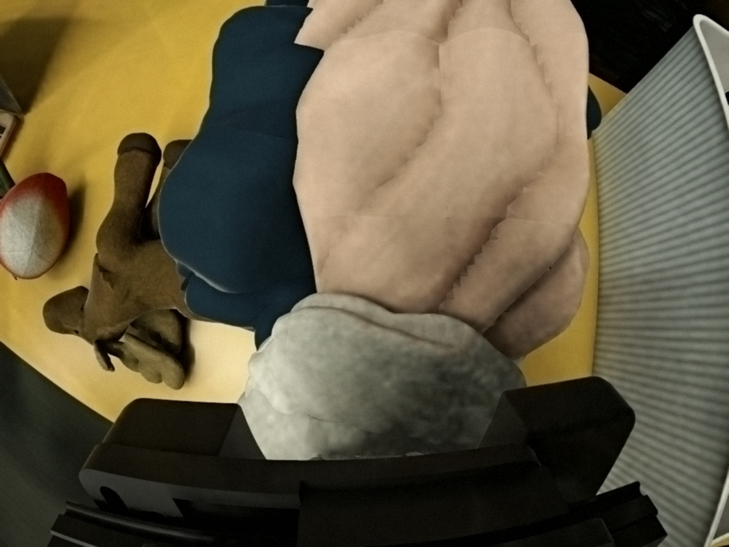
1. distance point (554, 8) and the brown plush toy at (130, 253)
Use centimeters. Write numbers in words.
twenty-six centimetres
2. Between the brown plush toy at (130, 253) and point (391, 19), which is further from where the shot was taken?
the brown plush toy at (130, 253)
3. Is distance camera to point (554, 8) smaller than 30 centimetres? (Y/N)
Y
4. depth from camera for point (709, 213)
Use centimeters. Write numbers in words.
fifteen centimetres
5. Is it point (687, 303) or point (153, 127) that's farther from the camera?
point (153, 127)
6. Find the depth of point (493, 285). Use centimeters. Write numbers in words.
thirteen centimetres
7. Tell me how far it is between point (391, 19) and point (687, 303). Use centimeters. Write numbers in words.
twenty-two centimetres
